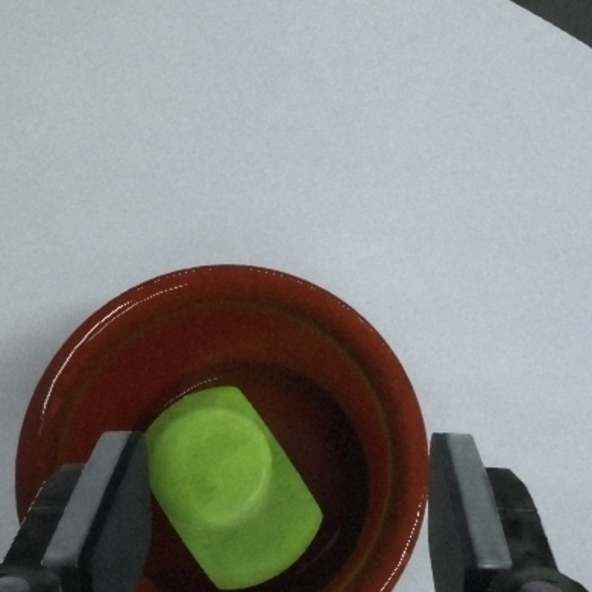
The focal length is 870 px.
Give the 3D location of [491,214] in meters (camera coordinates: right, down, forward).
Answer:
(0.066, -0.028, 0.296)

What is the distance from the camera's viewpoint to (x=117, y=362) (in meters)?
0.215

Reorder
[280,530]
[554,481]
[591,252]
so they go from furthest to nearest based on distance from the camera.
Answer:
1. [591,252]
2. [554,481]
3. [280,530]

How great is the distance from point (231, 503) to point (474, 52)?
0.219 m

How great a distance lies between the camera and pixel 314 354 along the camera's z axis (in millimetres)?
235

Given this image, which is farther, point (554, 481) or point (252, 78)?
point (252, 78)

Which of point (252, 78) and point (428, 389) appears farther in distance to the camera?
point (252, 78)

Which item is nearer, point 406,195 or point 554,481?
point 554,481

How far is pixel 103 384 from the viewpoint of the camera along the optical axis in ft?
0.714

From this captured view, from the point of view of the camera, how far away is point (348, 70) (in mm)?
312

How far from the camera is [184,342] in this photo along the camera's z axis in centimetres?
23.7

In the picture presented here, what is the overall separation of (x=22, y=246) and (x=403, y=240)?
127mm

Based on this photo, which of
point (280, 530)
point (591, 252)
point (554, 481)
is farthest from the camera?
point (591, 252)

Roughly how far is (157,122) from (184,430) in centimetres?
17.7

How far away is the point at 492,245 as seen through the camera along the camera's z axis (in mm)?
293

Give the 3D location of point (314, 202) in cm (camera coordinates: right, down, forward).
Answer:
(0.7, -3.2, 29.7)

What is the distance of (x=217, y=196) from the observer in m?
0.298

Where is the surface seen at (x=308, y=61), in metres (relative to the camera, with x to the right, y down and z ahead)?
(0.005, -0.084, 0.313)

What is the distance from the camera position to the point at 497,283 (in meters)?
0.289

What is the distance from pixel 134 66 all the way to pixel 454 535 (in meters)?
0.241

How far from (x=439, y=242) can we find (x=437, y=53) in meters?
0.072

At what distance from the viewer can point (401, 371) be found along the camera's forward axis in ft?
0.646

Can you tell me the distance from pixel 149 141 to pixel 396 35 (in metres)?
0.097
